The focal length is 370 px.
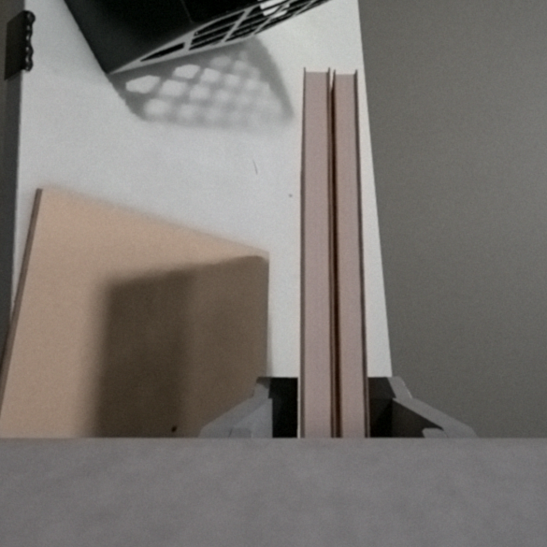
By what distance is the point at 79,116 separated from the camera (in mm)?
289

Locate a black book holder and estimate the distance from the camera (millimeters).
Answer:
(110, 15), 268 millimeters

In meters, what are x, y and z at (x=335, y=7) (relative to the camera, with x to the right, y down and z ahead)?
(0.139, -0.595, 0.754)

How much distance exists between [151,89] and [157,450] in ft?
1.14

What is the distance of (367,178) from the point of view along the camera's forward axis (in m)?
0.85

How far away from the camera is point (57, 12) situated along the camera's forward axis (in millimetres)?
276

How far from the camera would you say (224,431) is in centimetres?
10.6

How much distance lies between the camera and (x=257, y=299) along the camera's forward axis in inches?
17.66

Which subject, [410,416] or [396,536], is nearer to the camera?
[396,536]

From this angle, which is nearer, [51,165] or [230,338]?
[51,165]

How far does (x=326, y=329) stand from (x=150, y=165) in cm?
28.4

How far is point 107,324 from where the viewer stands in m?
0.29

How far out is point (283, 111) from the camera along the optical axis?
54.3 cm

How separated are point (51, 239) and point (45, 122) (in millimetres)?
86

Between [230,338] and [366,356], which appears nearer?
[366,356]

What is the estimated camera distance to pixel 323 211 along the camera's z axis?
12.1 cm

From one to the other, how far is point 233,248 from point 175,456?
13.35 inches

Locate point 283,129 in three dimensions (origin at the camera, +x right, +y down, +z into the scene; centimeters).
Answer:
(1.8, -22.1, 54.0)
